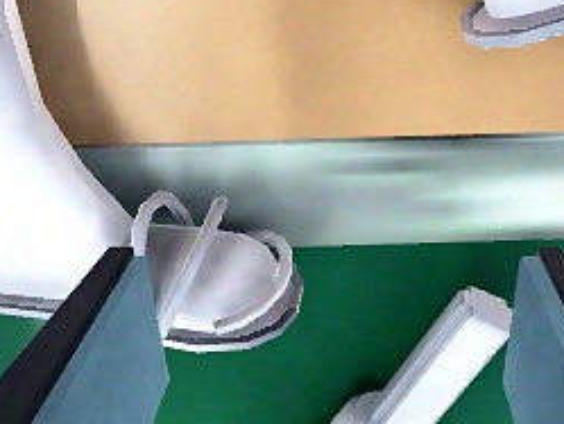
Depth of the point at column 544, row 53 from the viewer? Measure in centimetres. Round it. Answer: 14 centimeters.
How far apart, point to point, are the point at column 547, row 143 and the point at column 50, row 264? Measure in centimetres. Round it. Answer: approx 13 centimeters
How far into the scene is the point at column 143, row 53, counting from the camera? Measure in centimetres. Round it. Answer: Close to 15 centimeters.
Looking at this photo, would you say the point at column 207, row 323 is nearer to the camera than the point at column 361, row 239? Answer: yes
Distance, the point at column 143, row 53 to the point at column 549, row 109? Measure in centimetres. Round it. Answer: Looks like 10 centimeters.
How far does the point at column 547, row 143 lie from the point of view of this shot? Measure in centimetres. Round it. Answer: I'd estimate 15 centimeters.
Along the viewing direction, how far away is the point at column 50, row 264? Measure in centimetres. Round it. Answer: Its depth is about 16 centimeters.
